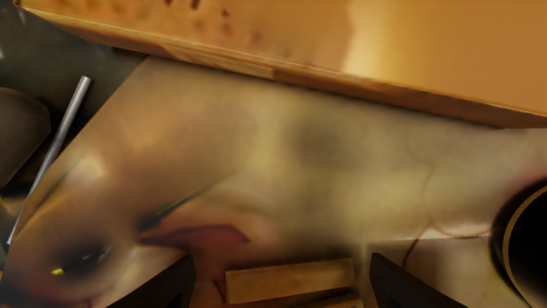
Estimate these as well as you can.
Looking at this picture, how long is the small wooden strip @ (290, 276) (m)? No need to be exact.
approximately 0.06 meters
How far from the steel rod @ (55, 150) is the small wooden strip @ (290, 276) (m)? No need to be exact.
approximately 0.14 meters
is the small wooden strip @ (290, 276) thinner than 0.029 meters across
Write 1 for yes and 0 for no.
1
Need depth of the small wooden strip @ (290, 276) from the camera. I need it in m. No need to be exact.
approximately 0.11 meters
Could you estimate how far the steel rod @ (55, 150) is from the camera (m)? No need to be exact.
approximately 0.12 meters
